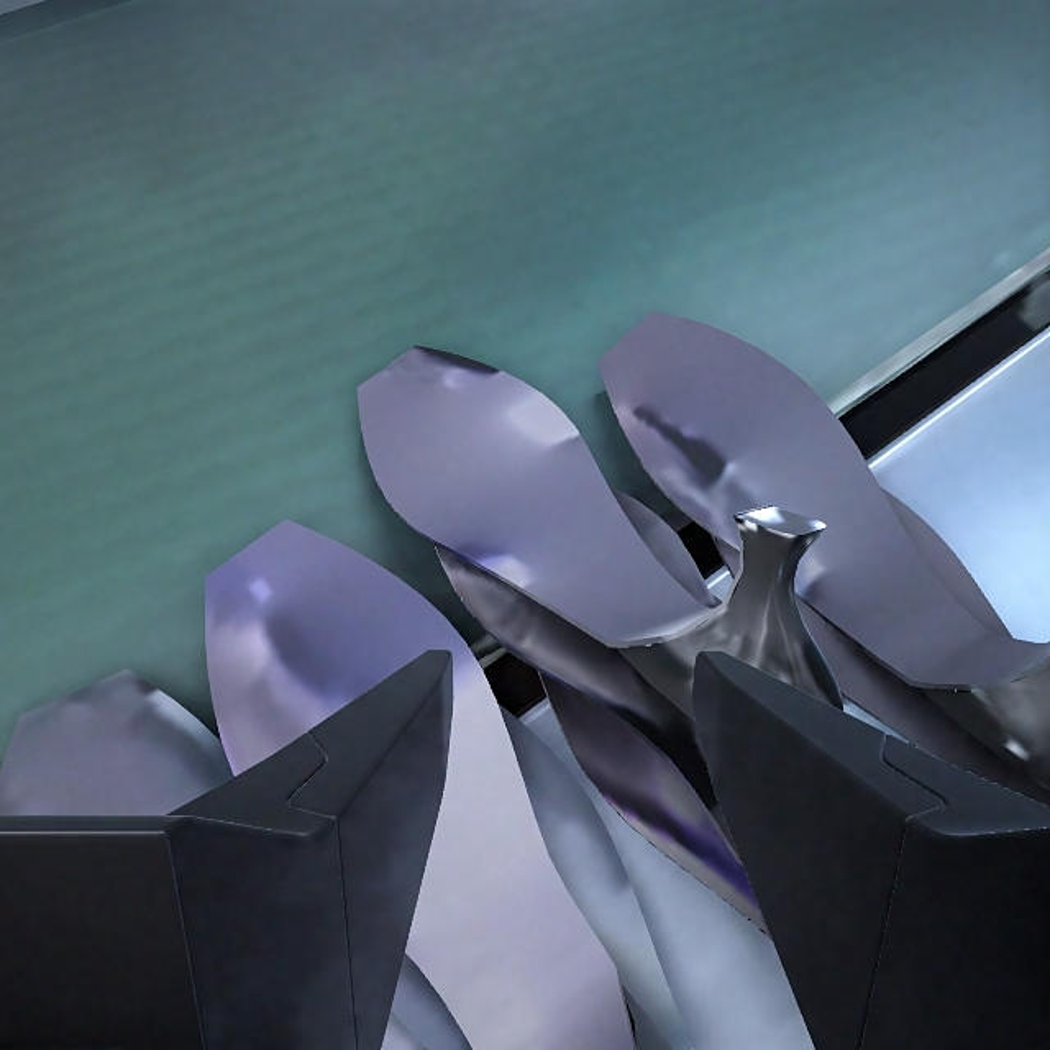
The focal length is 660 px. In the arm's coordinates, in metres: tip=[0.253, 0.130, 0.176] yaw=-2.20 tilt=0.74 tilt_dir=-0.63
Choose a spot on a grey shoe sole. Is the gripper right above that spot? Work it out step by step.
Grey shoe sole: pixel (515, 455)
Going straight down, the gripper lands at: (544, 761)
Gap right in the picture ≈ -0.011 m
Gap up in the picture ≈ 0.115 m
Picture right, in the arm's axes = (cos(yaw), sin(yaw)) = (cos(-2.20), sin(-2.20)) = (-0.589, -0.808)
Picture up, in the arm's axes = (-sin(yaw), cos(yaw)) = (0.808, -0.589)
Move = gap right × picture right + gap up × picture up = -0.011 × (-0.589, -0.808) + 0.115 × (0.808, -0.589) = (0.099, -0.059) m
New position = tip + move = (0.253, 0.130) + (0.099, -0.059) = (0.352, 0.071) m
Distance to move = √(0.099² + (-0.059)²) = 0.115 m
Lined up (within 0.02 m)? 0.115 ≥ 0.02, so no
